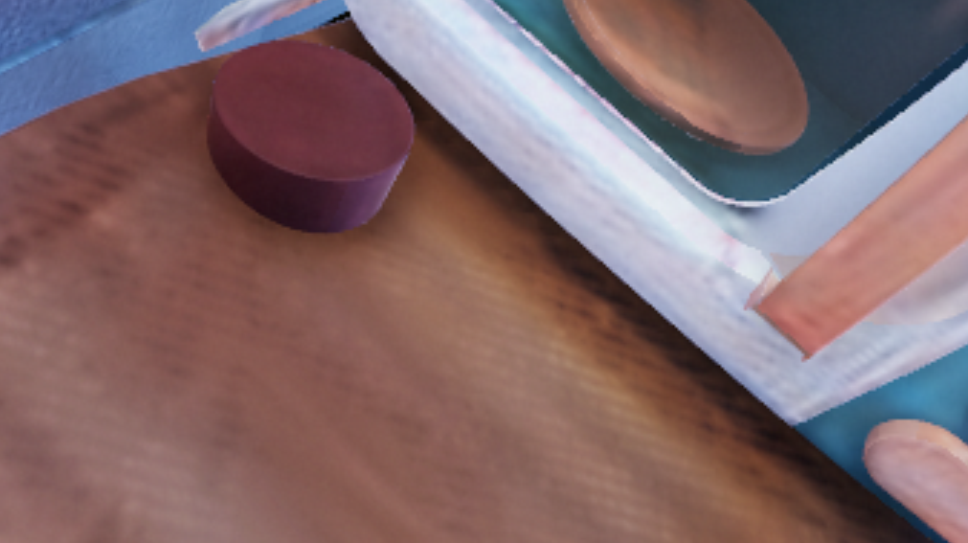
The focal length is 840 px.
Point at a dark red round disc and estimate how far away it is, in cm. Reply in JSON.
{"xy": [285, 165], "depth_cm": 15.8}
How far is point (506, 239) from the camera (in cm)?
19.8
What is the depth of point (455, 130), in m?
0.212
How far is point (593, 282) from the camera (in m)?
0.203
